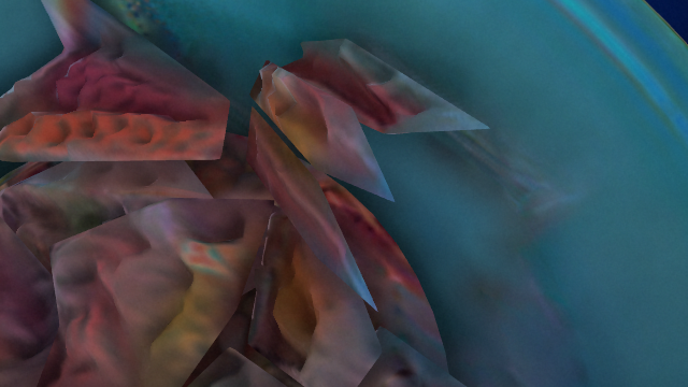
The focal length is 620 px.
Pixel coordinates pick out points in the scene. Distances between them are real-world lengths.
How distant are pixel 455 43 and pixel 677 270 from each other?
0.082 metres

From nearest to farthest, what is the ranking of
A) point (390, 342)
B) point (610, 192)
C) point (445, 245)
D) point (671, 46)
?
point (671, 46) → point (610, 192) → point (390, 342) → point (445, 245)

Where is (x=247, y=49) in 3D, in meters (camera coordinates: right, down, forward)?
(-0.032, -0.048, 0.208)

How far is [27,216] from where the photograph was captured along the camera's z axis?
197mm

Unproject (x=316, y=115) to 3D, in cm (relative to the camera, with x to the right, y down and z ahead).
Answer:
(-0.7, -2.0, 16.2)

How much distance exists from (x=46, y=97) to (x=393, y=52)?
4.21 inches

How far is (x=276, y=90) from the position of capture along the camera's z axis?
0.172 m

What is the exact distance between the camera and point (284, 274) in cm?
18.1

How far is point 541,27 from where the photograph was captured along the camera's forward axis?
154mm

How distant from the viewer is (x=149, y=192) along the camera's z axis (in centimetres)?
19.3

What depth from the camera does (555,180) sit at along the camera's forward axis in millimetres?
174

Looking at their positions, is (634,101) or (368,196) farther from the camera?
(368,196)

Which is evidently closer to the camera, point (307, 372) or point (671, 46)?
point (671, 46)

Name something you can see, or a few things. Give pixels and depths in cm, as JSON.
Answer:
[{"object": "filled packet", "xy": [268, 147], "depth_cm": 17.2}]

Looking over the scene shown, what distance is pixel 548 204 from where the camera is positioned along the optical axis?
17.9 centimetres

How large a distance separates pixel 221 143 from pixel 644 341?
0.125m

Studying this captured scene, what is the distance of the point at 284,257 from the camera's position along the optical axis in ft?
0.604

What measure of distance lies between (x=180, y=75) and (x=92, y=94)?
0.085ft
